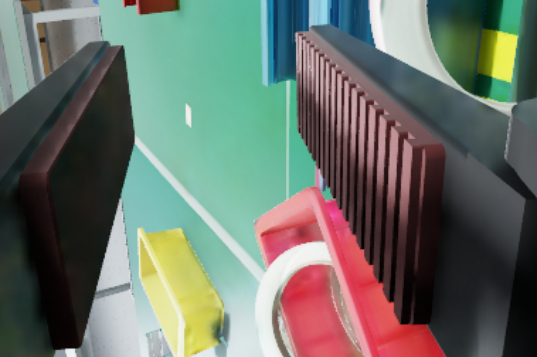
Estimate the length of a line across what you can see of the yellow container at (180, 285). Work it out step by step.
Real size ≈ 15.5 cm
Edges: (155, 232), (206, 349)
Apparent size = √((206 − 155)² + (349 − 232)²) = 128 px
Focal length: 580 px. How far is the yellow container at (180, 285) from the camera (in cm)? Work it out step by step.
Depth = focal length × real size / apparent size = 580 × 15.5 / 128 = 70.2 cm
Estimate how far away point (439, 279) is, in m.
0.06
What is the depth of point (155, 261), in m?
0.69
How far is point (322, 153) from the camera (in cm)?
10.2
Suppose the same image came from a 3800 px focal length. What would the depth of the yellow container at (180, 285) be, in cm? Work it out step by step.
Depth = focal length × real size / apparent size = 3800 × 15.5 / 128 = 460.2 cm
